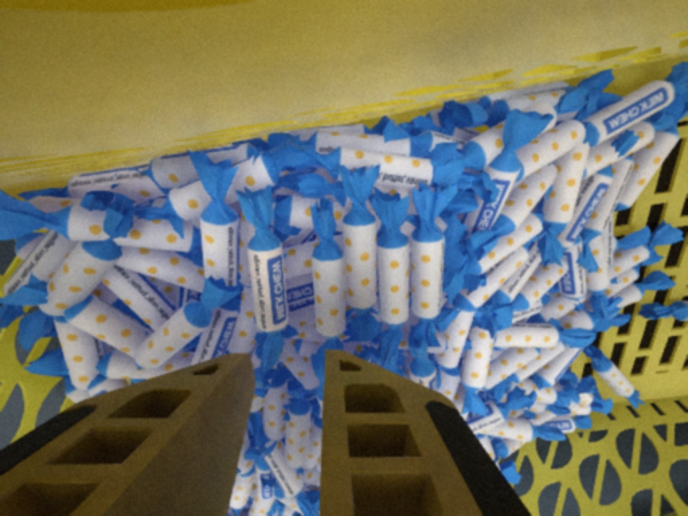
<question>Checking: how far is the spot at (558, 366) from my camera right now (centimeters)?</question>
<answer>About 17.8 centimeters</answer>
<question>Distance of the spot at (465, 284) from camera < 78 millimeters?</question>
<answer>No</answer>
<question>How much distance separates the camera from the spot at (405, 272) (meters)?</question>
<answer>About 0.113 meters</answer>
